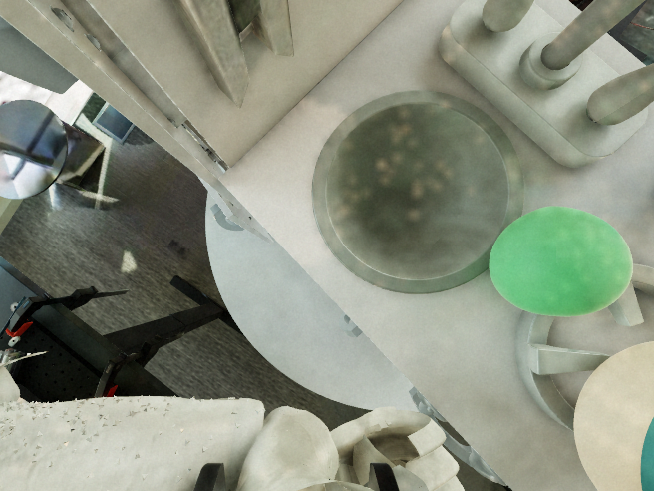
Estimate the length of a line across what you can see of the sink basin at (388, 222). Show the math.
True size ≈ 16.6 cm
Edge pixels: (361, 279), (470, 102)
Size in the image = √((470 - 361)² + (279 - 102)²) = 208 px
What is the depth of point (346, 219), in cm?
24.9
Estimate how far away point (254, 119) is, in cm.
18.7
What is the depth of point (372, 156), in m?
0.246
